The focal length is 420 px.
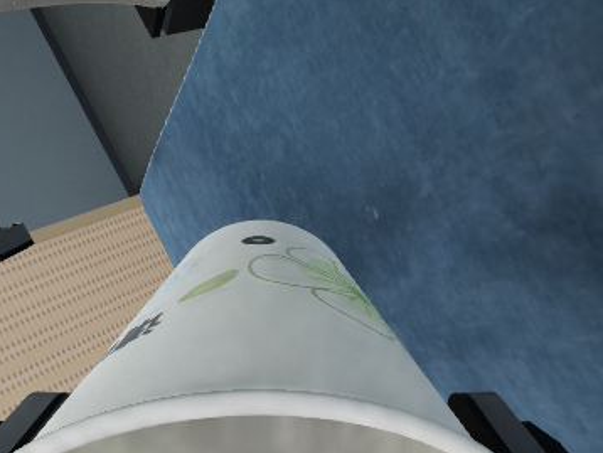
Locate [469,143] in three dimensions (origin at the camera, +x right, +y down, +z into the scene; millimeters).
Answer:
(94, -45, 252)

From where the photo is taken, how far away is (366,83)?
294 mm

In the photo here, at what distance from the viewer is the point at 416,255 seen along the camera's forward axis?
12.37 inches

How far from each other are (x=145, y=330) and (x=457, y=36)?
0.766 ft

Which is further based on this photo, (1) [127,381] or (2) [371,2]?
(2) [371,2]

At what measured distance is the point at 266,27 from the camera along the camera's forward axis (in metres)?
0.350

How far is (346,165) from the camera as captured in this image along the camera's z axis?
0.338 metres

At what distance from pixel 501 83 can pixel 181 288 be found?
0.212m

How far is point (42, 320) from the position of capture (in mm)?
956

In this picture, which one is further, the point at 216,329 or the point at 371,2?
the point at 371,2

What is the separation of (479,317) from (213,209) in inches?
15.07

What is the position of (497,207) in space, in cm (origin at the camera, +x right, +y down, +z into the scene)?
(11.2, -0.9, 25.2)

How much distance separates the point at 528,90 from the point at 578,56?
2.4 cm

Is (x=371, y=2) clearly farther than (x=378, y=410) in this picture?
Yes

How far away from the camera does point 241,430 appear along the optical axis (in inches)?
4.41

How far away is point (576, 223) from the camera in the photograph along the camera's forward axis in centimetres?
22.2

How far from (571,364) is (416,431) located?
26.7 cm

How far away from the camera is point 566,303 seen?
0.240 m

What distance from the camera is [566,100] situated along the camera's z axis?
20.8cm

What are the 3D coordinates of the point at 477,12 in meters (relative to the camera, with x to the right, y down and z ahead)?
(0.085, -0.103, 0.225)

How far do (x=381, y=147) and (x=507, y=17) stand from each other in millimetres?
107
